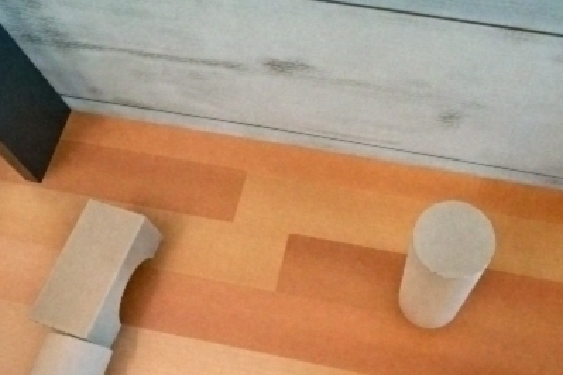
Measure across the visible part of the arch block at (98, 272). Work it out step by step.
Actual size ≈ 3.2 cm
Opposite edges: (60, 254), (125, 286)
Apparent size = √((125 − 60)² + (286 − 254)²) = 72 px
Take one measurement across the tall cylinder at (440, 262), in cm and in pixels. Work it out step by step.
Actual size ≈ 2.7 cm
Opposite edges: (409, 247), (476, 281)
Apparent size = √((476 − 409)² + (281 − 247)²) = 75 px
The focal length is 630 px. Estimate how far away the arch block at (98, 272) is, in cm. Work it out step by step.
Distance from the camera = focal length × actual size / apparent size = 630 × 3.2 / 72 = 28.0 cm
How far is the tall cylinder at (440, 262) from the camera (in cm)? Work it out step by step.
Distance from the camera = focal length × actual size / apparent size = 630 × 2.7 / 75 = 22.7 cm
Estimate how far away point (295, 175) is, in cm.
32.9
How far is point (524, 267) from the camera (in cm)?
30.6
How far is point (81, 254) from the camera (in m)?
0.284
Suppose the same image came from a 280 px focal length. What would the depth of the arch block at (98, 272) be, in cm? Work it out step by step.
Distance from the camera = focal length × actual size / apparent size = 280 × 3.2 / 72 = 12.4 cm
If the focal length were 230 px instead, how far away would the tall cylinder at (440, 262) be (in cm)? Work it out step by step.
Distance from the camera = focal length × actual size / apparent size = 230 × 2.7 / 75 = 8.3 cm
